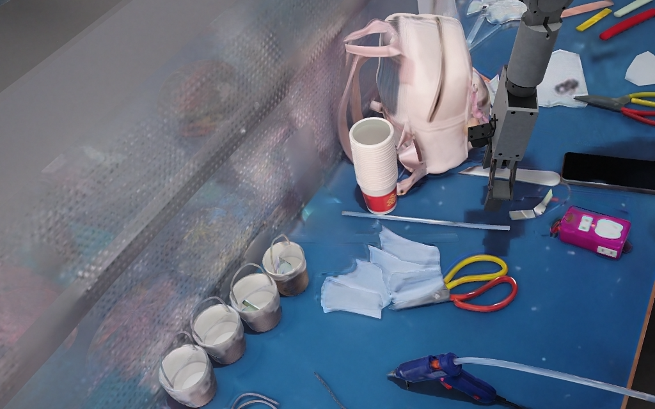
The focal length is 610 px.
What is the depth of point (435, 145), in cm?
108.7
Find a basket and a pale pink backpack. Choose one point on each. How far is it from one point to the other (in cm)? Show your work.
Basket: pixel (220, 326), depth ≈ 96.4 cm
Pale pink backpack: pixel (429, 103), depth ≈ 103.0 cm
Offset in the image plane ≈ 49.9 cm
Depth offset = 103.0 - 96.4 = 6.6 cm
Distance = √(offset in the image plane² + depth offset²) = √(49.9² + 6.6²) = 50.3 cm
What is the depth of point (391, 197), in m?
1.074
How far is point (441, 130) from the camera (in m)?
1.072
